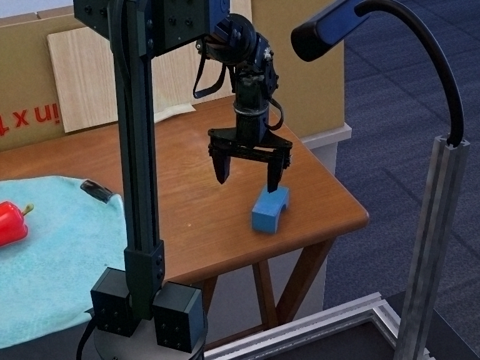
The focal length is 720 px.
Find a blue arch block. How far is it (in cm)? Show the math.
Location: (262, 209)
Edge pixels: (256, 202), (279, 213)
Apparent size = √((279 - 256)² + (213 - 202)²) = 25 px
Real size ≈ 3.2 cm
Depth = focal length · real size / apparent size = 720 · 3.2 / 25 = 92.2 cm
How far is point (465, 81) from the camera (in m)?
2.59
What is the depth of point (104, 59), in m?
1.03
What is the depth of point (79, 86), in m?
1.03
